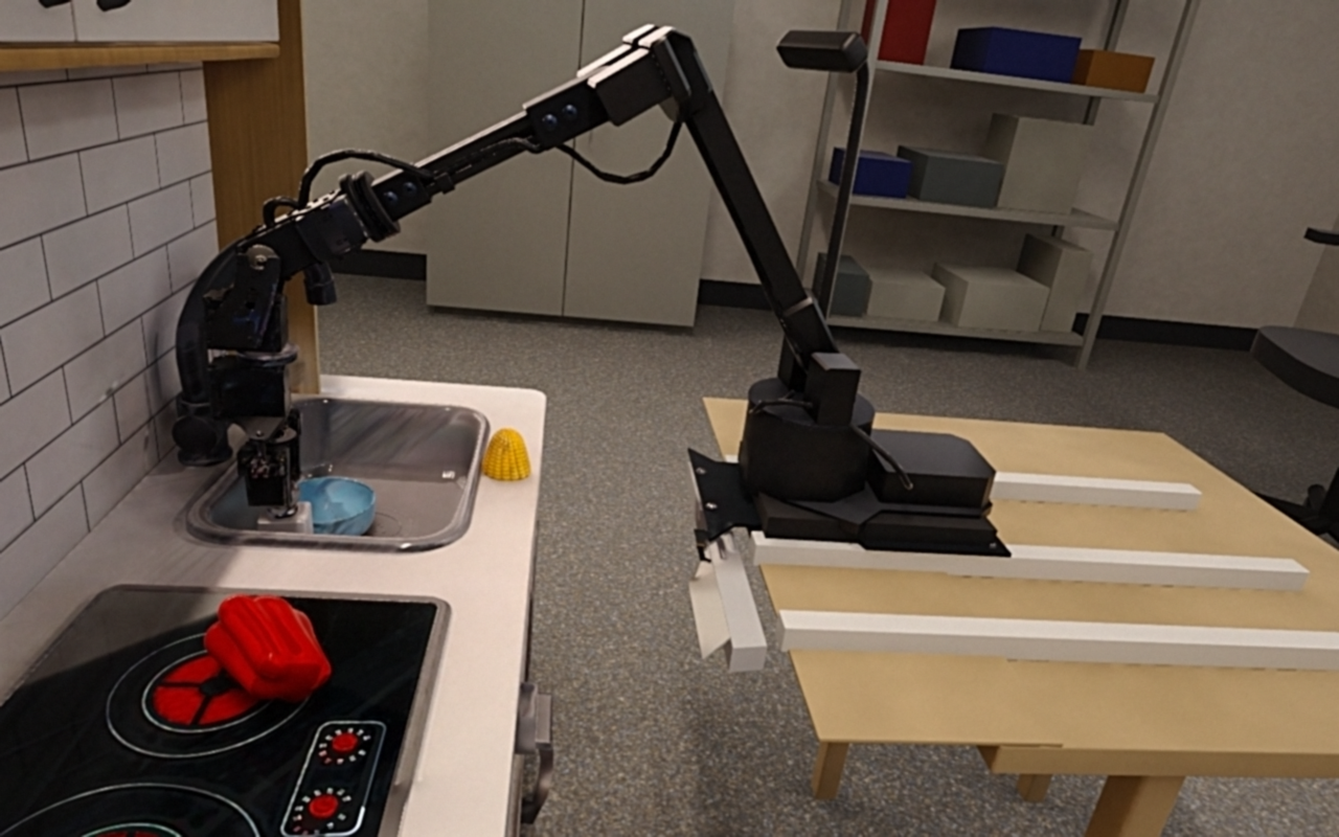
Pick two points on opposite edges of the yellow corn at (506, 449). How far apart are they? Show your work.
Real size ≈ 4.5 cm
Opposite edges: (506, 428), (506, 482)
Apparent size = 482 - 428 = 54 px
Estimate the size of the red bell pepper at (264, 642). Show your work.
Real size ≈ 6.6 cm
Opposite edges: (221, 601), (314, 689)
Apparent size = √((314 - 221)² + (689 - 601)²) = 128 px
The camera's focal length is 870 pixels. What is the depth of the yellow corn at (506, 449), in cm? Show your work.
Distance = focal length · real size / apparent size = 870 · 4.5 / 54 = 72.5 cm
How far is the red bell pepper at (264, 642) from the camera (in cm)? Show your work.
Distance = focal length · real size / apparent size = 870 · 6.6 / 128 = 44.9 cm
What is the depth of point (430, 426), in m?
0.83
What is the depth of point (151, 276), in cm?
65.2
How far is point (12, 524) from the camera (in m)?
0.50
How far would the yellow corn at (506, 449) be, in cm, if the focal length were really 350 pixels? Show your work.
Distance = focal length · real size / apparent size = 350 · 4.5 / 54 = 29.2 cm
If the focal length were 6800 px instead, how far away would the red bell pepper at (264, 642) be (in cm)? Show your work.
Distance = focal length · real size / apparent size = 6800 · 6.6 / 128 = 350.6 cm
